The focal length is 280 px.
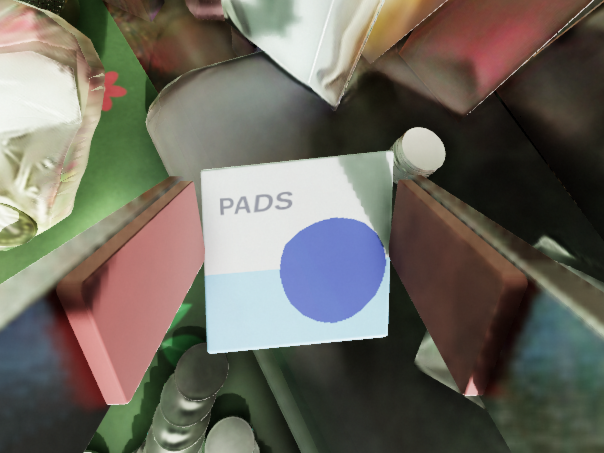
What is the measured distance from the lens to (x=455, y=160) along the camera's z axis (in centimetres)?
17.1

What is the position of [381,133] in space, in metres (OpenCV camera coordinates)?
(0.048, -0.056, 0.165)

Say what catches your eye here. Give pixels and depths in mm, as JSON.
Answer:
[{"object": "coin", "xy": [224, 442], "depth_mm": 138}]

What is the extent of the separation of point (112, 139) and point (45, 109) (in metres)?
0.049

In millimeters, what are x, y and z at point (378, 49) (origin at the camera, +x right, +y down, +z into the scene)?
(47, -109, 165)

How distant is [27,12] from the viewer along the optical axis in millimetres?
123

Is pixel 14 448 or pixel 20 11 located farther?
pixel 20 11

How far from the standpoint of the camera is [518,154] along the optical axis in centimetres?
18.2

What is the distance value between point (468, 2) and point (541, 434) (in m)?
0.181

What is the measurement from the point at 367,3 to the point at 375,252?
98 mm

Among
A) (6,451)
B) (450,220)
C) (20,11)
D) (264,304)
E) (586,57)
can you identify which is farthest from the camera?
(586,57)

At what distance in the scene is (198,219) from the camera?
0.075 meters

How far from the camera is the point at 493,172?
17.4cm

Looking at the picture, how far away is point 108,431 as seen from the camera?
13.5 cm

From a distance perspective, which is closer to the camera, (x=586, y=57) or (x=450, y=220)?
(x=450, y=220)

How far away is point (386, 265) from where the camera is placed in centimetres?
8.1

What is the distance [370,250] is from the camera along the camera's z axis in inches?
3.20

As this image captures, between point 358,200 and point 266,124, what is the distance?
0.301ft
